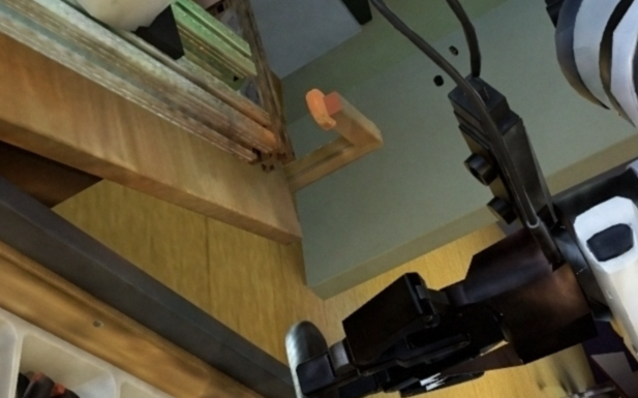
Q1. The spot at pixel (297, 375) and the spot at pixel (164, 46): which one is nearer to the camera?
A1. spot at pixel (297, 375)

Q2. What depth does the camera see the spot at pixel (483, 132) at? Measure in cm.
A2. 46.2

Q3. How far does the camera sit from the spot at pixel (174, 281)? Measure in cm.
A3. 221.3

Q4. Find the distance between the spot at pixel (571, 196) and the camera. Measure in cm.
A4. 47.4

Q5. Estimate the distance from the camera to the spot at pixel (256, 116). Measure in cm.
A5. 73.0

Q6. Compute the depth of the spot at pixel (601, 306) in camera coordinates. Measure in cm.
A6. 45.6

